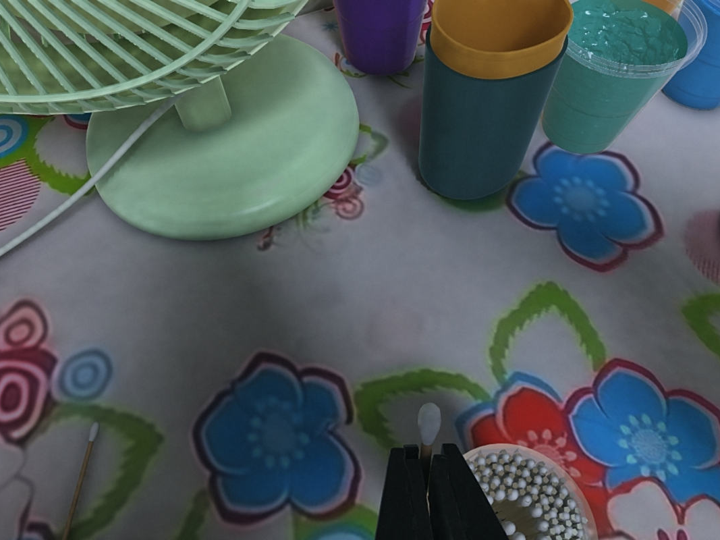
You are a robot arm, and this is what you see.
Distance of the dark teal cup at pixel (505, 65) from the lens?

about 0.229 m

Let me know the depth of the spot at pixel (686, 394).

about 0.256 m

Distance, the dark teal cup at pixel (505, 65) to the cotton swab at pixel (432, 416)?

about 0.189 m

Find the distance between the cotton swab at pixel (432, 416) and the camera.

about 0.089 m

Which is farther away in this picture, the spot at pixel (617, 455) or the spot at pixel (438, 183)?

the spot at pixel (438, 183)

